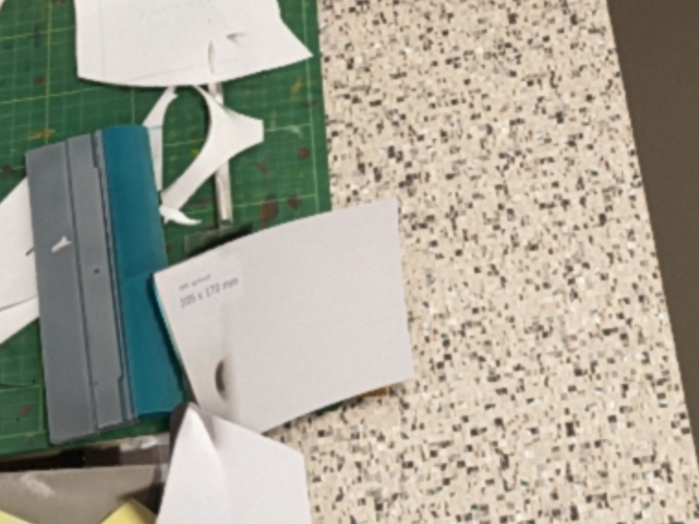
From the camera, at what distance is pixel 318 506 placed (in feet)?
3.772

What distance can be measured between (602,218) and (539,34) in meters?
0.133

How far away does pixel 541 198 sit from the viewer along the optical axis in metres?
1.235

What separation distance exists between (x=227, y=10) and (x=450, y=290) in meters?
0.239

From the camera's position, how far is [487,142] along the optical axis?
126.2 centimetres

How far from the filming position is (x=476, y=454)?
1152 mm

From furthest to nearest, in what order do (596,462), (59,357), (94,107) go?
(94,107) → (59,357) → (596,462)

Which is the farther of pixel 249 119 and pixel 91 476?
pixel 249 119

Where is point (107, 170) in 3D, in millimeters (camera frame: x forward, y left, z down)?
(1279, 132, -50)

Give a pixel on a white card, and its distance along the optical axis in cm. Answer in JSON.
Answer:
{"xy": [290, 323], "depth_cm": 118.0}

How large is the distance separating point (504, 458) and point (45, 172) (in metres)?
0.316

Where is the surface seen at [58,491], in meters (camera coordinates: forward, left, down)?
(1.174, 0.145, 0.115)

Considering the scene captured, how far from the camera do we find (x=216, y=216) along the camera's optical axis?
126.1 cm

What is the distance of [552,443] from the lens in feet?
3.768

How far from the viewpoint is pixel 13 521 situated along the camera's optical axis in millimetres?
1163

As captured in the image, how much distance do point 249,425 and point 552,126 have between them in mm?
242

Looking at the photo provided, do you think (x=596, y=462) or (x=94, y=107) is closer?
(x=596, y=462)

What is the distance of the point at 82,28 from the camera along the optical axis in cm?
135.4
